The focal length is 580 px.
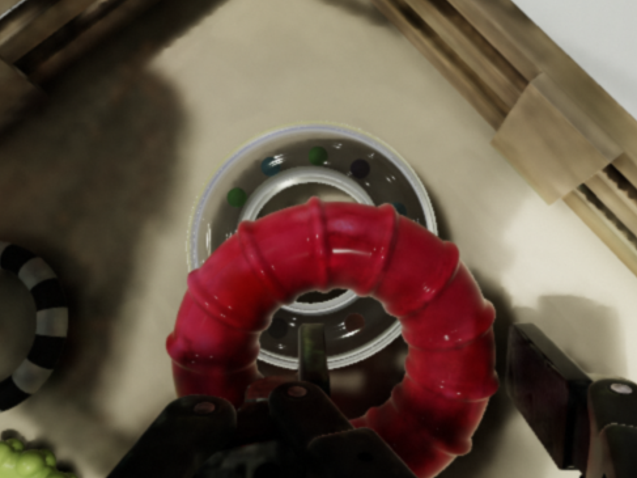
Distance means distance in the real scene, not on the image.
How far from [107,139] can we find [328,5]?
0.327ft

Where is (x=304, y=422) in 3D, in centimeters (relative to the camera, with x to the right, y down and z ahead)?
(-0.3, 3.4, 11.0)

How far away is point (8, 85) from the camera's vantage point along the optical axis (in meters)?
0.204

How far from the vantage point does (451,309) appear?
0.156 m

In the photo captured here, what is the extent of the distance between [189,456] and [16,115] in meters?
0.173

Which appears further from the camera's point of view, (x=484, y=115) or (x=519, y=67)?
(x=484, y=115)

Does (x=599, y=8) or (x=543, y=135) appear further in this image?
(x=599, y=8)

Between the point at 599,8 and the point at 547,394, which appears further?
the point at 599,8

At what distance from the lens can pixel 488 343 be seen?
0.163 m

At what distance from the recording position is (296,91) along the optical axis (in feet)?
0.714

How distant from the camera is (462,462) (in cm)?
19.2

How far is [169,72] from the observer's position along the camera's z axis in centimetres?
22.2

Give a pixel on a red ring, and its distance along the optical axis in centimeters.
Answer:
(229, 345), 15.8 centimeters

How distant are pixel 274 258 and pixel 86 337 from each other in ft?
0.311

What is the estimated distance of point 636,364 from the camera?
0.194 meters

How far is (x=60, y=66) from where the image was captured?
0.221 meters

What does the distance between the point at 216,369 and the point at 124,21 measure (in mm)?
147

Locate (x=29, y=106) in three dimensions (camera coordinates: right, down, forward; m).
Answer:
(-0.112, -0.051, 0.220)
